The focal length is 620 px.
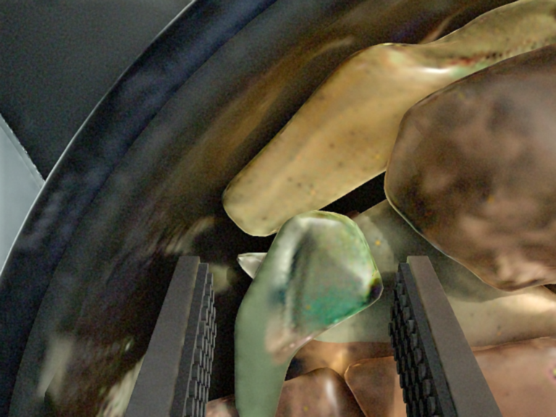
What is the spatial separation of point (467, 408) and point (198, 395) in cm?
4.7

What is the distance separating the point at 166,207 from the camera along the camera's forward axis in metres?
0.128

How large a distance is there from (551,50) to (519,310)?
66mm

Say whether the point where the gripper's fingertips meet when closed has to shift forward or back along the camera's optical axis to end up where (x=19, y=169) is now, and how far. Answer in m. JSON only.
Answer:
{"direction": "forward", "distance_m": 0.025}

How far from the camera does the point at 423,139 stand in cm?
12.5

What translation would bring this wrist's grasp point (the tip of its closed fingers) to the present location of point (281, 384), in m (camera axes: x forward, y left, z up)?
(0.014, 0.005, -0.024)

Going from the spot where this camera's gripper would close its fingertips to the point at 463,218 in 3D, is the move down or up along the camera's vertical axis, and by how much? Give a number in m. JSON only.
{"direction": "up", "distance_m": 0.018}

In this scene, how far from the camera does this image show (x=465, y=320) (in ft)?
0.504

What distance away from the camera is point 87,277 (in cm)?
11.8

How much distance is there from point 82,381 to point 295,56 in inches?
3.19

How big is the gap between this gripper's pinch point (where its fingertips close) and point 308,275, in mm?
8

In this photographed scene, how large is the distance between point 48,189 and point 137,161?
17 mm

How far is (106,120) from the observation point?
0.108m

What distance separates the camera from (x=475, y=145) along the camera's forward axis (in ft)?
0.384

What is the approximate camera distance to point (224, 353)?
7.08 inches

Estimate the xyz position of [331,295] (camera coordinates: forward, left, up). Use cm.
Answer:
(14.9, -1.3, -2.1)

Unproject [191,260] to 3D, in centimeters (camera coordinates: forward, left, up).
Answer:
(13.5, 1.9, -1.1)

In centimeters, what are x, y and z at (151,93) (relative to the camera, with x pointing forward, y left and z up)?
(10.8, 2.2, 2.0)

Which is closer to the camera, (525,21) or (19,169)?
(525,21)

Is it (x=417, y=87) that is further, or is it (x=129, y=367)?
(x=129, y=367)

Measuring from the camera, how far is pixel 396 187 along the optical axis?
134mm

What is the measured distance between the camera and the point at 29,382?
121 millimetres

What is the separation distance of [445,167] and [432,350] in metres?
0.036

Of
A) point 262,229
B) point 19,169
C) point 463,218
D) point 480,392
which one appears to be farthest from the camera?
point 19,169

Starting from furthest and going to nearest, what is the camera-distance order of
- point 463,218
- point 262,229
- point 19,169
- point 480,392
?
point 19,169
point 262,229
point 463,218
point 480,392

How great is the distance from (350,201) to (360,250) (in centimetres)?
3.0

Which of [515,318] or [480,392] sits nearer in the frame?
[480,392]
